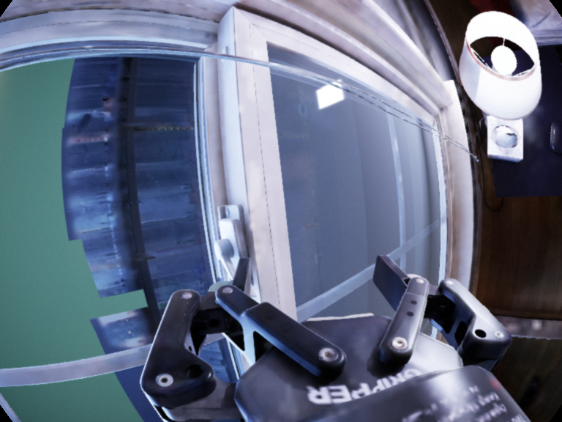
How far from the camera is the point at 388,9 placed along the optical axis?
0.905 ft

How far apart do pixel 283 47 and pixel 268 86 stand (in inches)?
2.26

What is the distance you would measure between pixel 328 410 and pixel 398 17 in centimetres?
54.1

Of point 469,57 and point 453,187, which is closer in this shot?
point 469,57

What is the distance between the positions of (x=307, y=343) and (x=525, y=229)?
5.047 feet

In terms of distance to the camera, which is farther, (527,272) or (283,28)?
(527,272)

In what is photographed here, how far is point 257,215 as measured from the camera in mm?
162

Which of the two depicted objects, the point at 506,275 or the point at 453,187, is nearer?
the point at 453,187

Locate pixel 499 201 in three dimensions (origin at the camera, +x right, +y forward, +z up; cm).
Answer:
(123.5, 92.3, 5.2)

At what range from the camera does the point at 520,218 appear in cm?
82.0

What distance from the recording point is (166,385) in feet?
0.162

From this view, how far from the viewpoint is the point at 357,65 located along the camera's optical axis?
0.858 feet

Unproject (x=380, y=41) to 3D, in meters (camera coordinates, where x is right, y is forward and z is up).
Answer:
(0.134, 0.241, 0.229)

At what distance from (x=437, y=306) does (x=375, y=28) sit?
29.7 cm

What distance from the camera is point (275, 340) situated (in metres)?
0.071

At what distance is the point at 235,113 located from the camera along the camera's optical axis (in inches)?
6.19

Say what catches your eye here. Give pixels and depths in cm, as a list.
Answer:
- long thin cord (195, 52): 7.0 cm
- lamp (516, 100): 25.6 cm

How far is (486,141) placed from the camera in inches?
36.69
